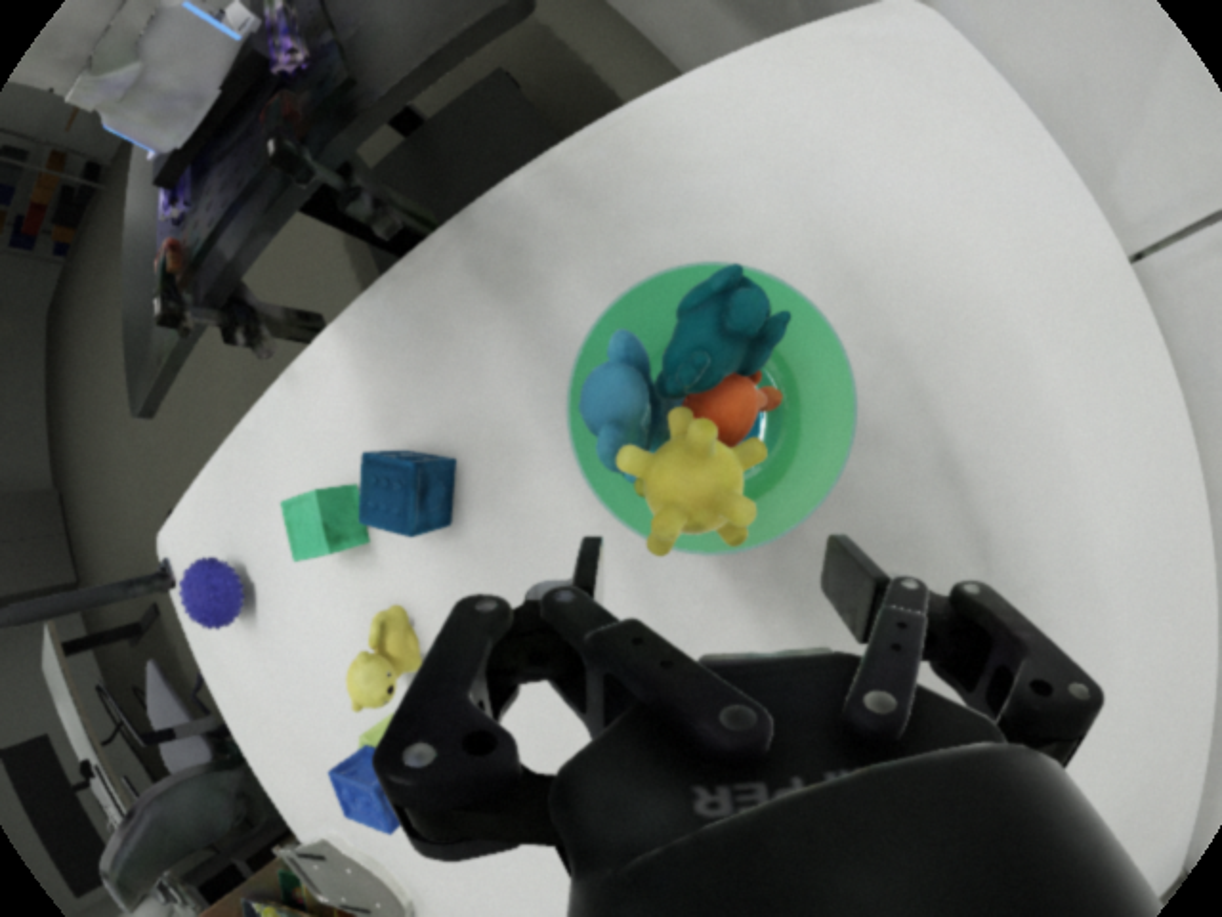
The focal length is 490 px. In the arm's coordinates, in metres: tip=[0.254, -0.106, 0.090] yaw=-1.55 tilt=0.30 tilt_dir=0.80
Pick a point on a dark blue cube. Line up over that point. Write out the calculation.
Dark blue cube: pixel (411, 497)
Spot straight below the gripper: (719, 524)
Error right in the image ≈ -0.208 m
Error up in the image ≈ -0.003 m
Image right, in the arm's axes = (cos(yaw), sin(yaw)) = (cos(-1.55), sin(-1.55)) = (0.021, -1.000)
Image up, in the arm's axes = (-sin(yaw), cos(yaw)) = (1.000, 0.021)
Move = error right × image right + error up × image up = -0.208 × (0.021, -1.000) + (-0.003) × (1.000, 0.021) = (-0.007, 0.208) m
Target = tip + move = (0.254, -0.106) + (-0.007, 0.208) = (0.247, 0.102) m
Length of the move = √((-0.007)² + 0.208²) = 0.208 m
Lined up before moving (within 0.02 m)? 0.208 ≥ 0.02, so no
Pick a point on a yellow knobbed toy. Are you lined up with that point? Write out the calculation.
Yellow knobbed toy: pixel (682, 493)
Spot straight below the gripper: (719, 524)
Error right in the image ≈ -0.017 m
Error up in the image ≈ 0.014 m
Image right, in the arm's axes = (cos(yaw), sin(yaw)) = (cos(-1.55), sin(-1.55)) = (0.021, -1.000)
Image up, in the arm's axes = (-sin(yaw), cos(yaw)) = (1.000, 0.021)
Move = error right × image right + error up × image up = -0.017 × (0.021, -1.000) + 0.014 × (1.000, 0.021) = (0.014, 0.017) m
Target = tip + move = (0.254, -0.106) + (0.014, 0.017) = (0.268, -0.089) m
Length of the move = √(0.014² + 0.017²) = 0.022 m
Lined up (within 0.02 m)? 0.022 ≥ 0.02, so no
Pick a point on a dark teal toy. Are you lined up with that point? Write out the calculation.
Dark teal toy: pixel (728, 316)
Spot straight below the gripper: (719, 524)
Error right in the image ≈ 0.004 m
Error up in the image ≈ 0.097 m
Image right, in the arm's axes = (cos(yaw), sin(yaw)) = (cos(-1.55), sin(-1.55)) = (0.021, -1.000)
Image up, in the arm's axes = (-sin(yaw), cos(yaw)) = (1.000, 0.021)
Move = error right × image right + error up × image up = 0.004 × (0.021, -1.000) + 0.097 × (1.000, 0.021) = (0.097, -0.002) m
Target = tip + move = (0.254, -0.106) + (0.097, -0.002) = (0.351, -0.108) m
Length of the move = √(0.097² + (-0.002)²) = 0.097 m
Lined up (within 0.02 m)? 0.097 ≥ 0.02, so no
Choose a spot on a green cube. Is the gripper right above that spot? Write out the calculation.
Green cube: pixel (316, 530)
Spot straight below the gripper: (719, 524)
Error right in the image ≈ -0.316 m
Error up in the image ≈ -0.036 m
Image right, in the arm's axes = (cos(yaw), sin(yaw)) = (cos(-1.55), sin(-1.55)) = (0.021, -1.000)
Image up, in the arm's axes = (-sin(yaw), cos(yaw)) = (1.000, 0.021)
Move = error right × image right + error up × image up = -0.316 × (0.021, -1.000) + (-0.036) × (1.000, 0.021) = (-0.043, 0.315) m
Target = tip + move = (0.254, -0.106) + (-0.043, 0.315) = (0.211, 0.209) m
Length of the move = √((-0.043)² + 0.315²) = 0.318 m
Lined up (within 0.02 m)? 0.318 ≥ 0.02, so no
